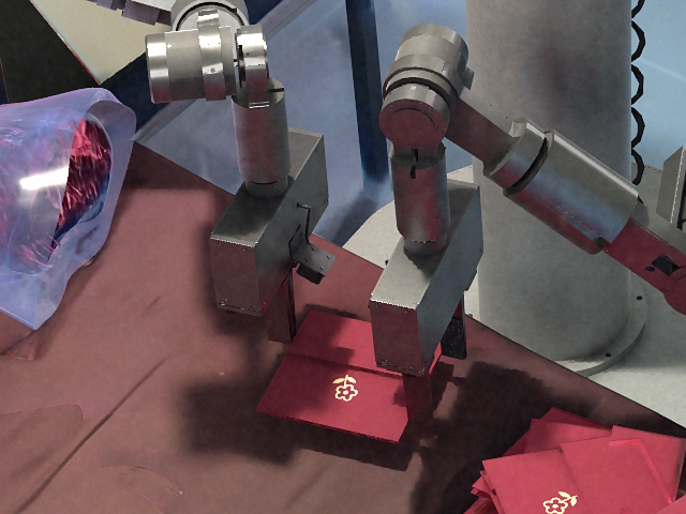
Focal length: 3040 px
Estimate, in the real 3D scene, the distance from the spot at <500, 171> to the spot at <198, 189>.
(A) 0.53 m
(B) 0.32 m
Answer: (A)
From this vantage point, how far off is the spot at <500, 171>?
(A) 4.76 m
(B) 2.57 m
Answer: (B)
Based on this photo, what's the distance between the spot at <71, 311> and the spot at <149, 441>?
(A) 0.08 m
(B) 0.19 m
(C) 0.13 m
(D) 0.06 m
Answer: (B)
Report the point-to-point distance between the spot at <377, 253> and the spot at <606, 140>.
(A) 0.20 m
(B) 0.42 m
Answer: (B)
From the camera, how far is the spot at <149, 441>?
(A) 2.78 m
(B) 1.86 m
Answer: (A)
